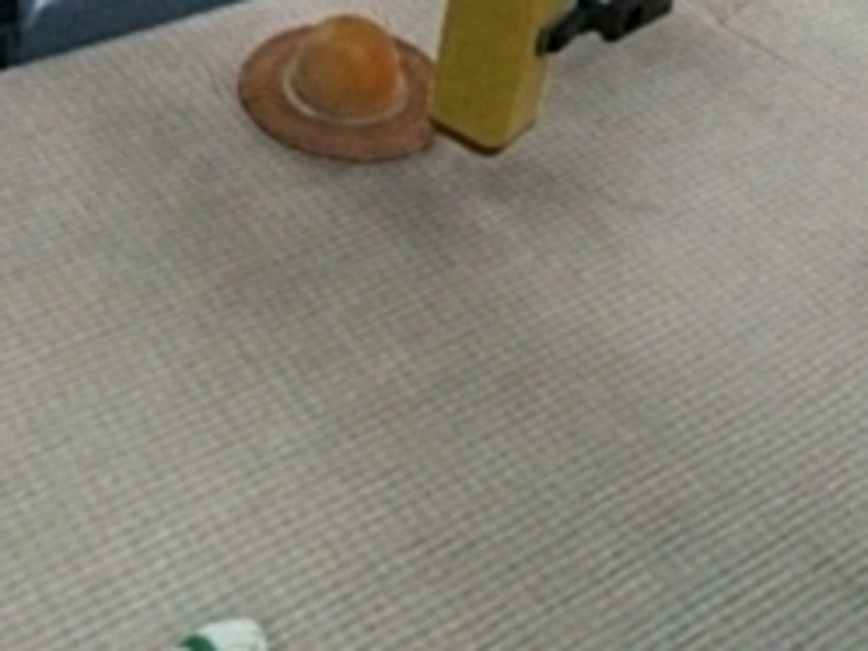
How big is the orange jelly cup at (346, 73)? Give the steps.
Actual size ≈ 8.0 cm
Edges: (308, 35), (388, 115)
Size in the image = √((388 − 308)² + (115 − 35)²) = 113 px
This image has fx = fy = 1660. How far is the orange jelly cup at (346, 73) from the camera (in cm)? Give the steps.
Distance = focal length × actual size ÷ size in the image = 1660 × 8.0 ÷ 113 = 117.5 cm
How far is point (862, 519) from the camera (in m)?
0.979
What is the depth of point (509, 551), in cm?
93.4
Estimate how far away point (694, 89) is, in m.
1.261
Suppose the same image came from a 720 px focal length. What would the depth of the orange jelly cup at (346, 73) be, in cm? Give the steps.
Distance = focal length × actual size ÷ size in the image = 720 × 8.0 ÷ 113 = 51.0 cm
